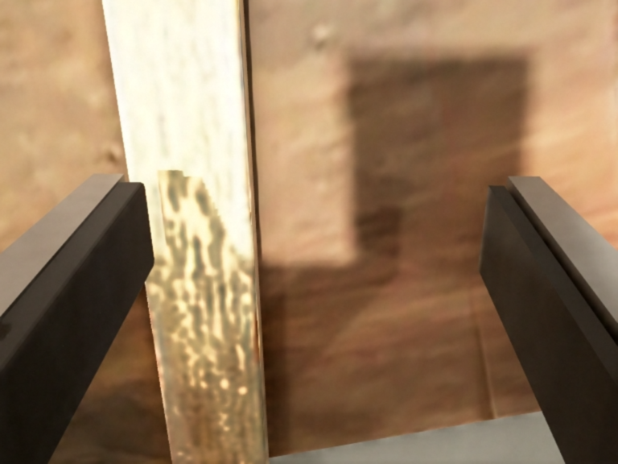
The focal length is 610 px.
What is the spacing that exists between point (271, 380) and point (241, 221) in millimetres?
40

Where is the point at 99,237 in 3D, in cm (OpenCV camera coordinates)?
(-2.2, 0.1, 6.4)

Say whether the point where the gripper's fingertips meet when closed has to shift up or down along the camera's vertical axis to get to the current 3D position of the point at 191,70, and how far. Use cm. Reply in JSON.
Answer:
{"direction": "up", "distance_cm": 2.4}

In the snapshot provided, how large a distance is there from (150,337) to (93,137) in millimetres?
42

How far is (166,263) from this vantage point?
110 millimetres

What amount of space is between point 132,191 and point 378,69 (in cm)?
4.6

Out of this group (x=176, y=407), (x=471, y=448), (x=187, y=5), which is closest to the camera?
(x=187, y=5)

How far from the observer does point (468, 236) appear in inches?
4.42

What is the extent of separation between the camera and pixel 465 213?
110mm

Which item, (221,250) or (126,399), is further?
(126,399)

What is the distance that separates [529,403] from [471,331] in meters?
0.023

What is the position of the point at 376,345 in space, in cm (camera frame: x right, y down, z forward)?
(1.4, 2.3, 12.3)

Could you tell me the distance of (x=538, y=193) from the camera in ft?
0.241

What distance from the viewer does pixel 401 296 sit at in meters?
0.118

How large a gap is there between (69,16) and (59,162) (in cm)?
2.5

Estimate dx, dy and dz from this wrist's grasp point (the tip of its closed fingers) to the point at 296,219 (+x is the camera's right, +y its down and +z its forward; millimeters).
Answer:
(-3, -1, 30)

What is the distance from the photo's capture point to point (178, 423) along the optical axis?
126 mm

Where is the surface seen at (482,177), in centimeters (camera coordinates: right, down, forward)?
(3.0, -1.0, 10.7)

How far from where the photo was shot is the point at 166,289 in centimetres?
11.2

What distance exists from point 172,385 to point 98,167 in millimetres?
45

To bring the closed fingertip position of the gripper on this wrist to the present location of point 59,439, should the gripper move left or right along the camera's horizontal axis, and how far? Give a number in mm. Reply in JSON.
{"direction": "left", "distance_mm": 23}

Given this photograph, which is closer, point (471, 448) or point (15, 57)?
point (15, 57)

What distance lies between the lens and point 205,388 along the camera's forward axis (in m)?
0.122

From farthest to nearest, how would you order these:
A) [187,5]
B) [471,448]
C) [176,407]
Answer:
[471,448], [176,407], [187,5]

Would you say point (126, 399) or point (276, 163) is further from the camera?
point (126, 399)

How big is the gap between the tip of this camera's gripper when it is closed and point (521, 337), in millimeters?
30

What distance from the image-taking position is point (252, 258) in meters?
0.109
